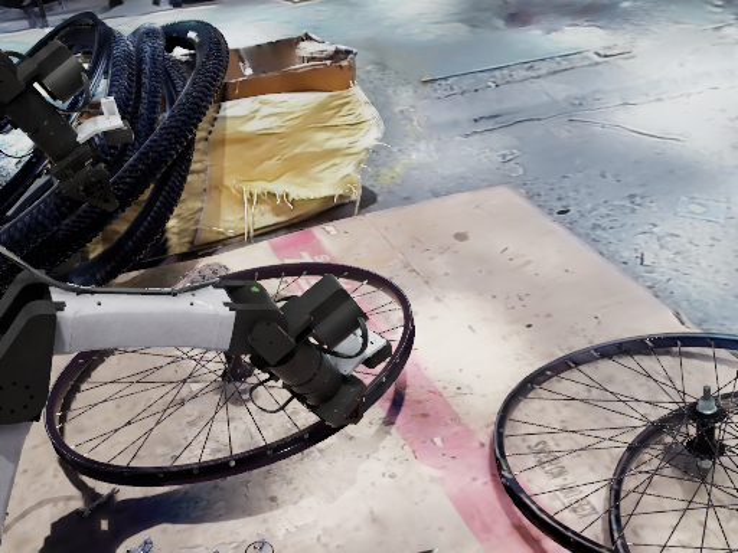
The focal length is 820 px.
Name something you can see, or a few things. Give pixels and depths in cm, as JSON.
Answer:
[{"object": "bicycle wheel", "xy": [301, 439], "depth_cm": 104.5}]

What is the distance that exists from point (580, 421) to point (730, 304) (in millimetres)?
482

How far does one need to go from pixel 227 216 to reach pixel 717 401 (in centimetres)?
102.3

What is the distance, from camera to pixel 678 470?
3.802ft

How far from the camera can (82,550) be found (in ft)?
3.508

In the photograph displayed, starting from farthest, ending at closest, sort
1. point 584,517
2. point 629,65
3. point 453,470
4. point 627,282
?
point 629,65, point 627,282, point 453,470, point 584,517

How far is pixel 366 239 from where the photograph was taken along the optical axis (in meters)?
1.752

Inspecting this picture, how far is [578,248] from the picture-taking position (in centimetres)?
170.4

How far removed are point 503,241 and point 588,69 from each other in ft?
3.544

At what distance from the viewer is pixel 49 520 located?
43.88 inches

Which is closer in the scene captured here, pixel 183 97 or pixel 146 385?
pixel 146 385

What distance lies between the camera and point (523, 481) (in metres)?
1.149

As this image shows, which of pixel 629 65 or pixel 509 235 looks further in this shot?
pixel 629 65

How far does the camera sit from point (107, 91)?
1.512m

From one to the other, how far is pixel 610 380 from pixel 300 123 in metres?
0.818

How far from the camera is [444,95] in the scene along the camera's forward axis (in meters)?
2.393

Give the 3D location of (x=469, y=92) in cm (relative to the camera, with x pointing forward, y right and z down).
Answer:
(241.3, 29.6, -54.3)

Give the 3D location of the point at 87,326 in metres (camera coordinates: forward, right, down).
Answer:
(0.789, -0.272, 0.048)
